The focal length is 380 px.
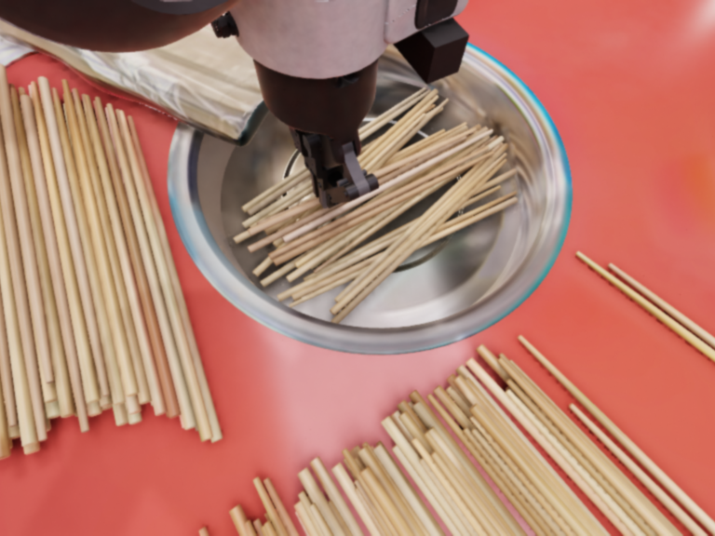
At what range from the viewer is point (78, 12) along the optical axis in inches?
3.82

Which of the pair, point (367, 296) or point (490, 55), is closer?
point (367, 296)

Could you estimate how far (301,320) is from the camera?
0.300 metres

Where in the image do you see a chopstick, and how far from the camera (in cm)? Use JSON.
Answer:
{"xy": [439, 408], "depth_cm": 27.2}

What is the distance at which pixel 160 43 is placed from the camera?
120 mm

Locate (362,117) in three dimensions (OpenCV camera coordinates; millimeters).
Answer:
(4, -98, 248)

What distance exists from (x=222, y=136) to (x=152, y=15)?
262mm

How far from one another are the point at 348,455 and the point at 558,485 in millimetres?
140

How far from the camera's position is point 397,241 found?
1.236 feet

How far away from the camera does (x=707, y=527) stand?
0.800 ft

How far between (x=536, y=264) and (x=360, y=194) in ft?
0.546

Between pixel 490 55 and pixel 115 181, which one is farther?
pixel 490 55

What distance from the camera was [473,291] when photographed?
37.2 cm

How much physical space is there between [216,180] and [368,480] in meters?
0.312

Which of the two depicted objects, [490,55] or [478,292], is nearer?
[478,292]

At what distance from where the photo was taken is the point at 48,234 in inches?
12.03

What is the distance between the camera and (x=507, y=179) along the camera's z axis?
422mm

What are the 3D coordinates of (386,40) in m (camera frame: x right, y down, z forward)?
(0.016, -0.119, 0.199)
